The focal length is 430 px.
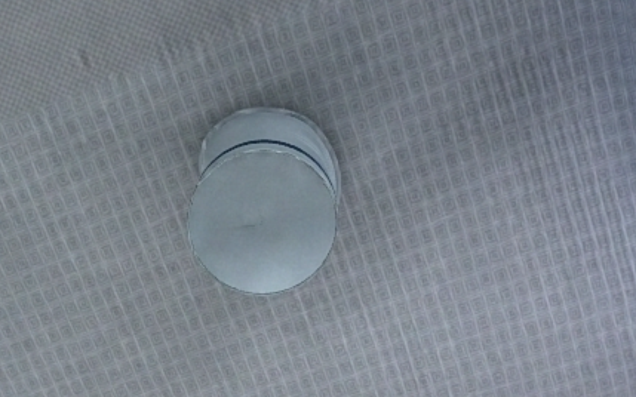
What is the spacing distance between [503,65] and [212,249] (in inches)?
6.72

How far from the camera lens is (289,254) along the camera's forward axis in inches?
5.82

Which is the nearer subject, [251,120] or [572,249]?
[251,120]

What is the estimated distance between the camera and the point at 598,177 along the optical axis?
240mm

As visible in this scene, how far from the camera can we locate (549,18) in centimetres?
21.8

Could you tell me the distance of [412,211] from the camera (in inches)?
9.30

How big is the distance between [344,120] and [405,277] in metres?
0.092

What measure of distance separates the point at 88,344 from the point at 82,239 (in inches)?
2.43

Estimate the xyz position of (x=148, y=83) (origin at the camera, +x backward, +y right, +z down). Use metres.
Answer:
(-0.208, -0.087, -0.059)

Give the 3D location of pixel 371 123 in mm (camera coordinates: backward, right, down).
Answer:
(-223, 26, -39)

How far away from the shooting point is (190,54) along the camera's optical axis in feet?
0.676

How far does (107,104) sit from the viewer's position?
20.8 cm

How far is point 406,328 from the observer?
0.252 metres

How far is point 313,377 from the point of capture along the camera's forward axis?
0.838ft

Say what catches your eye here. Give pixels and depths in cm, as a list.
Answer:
- white container (289,188): 14.2 cm

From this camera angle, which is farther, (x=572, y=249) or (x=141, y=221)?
(x=572, y=249)

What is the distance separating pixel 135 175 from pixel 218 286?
0.247ft

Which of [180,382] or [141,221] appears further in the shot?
[180,382]
